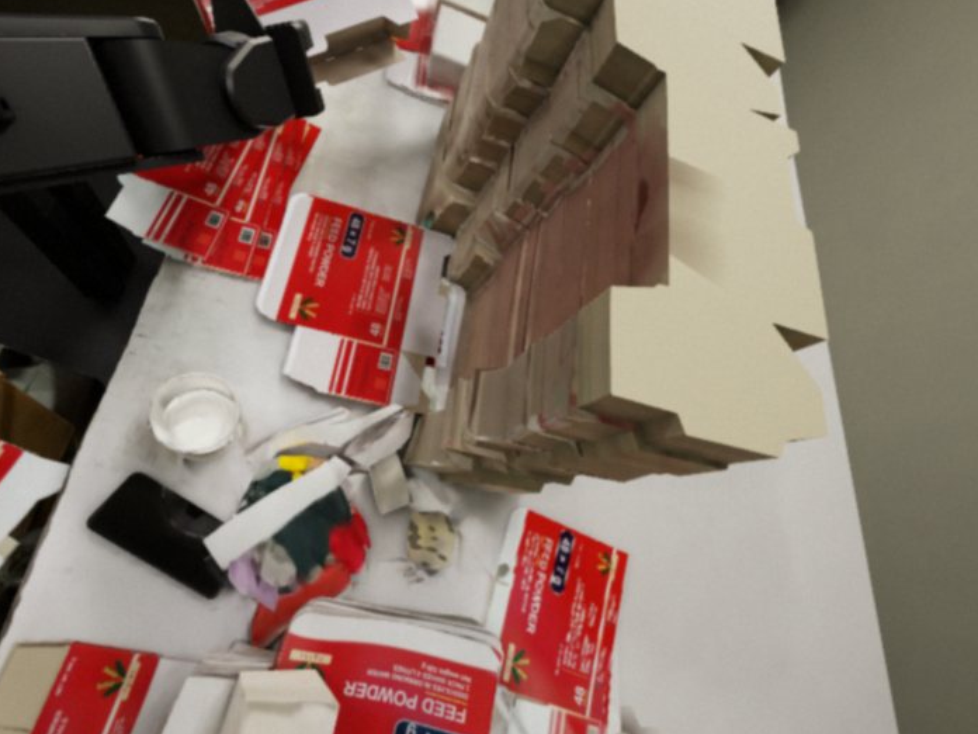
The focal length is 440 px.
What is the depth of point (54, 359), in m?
1.096
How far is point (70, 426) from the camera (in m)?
0.709
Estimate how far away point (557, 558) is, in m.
0.652
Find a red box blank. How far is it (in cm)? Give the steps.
Position in the image: (374, 350)
Opposite edges: (268, 284), (442, 322)
Size in the image = √((442 - 268)² + (322 - 284)²) = 178 px
Physical size ≈ 25.9 cm
Distance = focal length × physical size / size in the image = 440 × 25.9 / 178 = 64.0 cm
